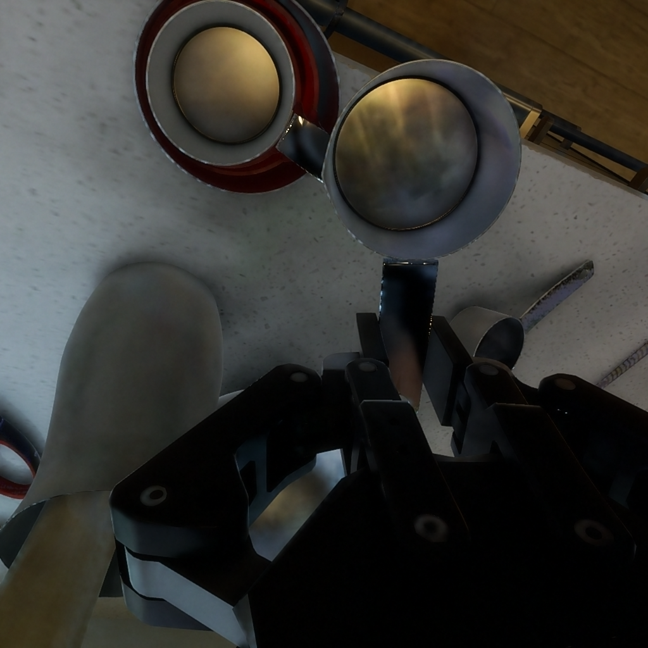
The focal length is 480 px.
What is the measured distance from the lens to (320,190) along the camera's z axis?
28.1 cm

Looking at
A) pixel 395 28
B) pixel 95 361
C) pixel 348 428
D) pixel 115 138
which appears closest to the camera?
pixel 348 428

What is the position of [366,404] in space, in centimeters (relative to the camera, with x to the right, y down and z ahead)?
(0.9, 1.7, 10.3)

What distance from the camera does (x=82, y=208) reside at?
0.874ft

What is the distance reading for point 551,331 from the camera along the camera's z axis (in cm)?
38.3

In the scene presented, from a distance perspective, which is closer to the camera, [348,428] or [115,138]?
[348,428]

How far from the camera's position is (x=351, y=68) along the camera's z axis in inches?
9.63

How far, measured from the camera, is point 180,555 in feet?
0.264

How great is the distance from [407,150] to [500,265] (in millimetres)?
198

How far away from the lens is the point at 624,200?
12.53 inches

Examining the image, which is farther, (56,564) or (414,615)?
(56,564)

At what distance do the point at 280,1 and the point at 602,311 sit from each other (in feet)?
1.037

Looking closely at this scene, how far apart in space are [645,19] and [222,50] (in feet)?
4.352

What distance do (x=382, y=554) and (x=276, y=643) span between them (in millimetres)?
21

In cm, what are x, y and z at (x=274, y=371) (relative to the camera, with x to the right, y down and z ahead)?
(-1.2, 1.2, 12.3)

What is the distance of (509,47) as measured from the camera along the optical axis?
1.108 meters

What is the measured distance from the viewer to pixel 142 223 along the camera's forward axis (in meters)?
0.277
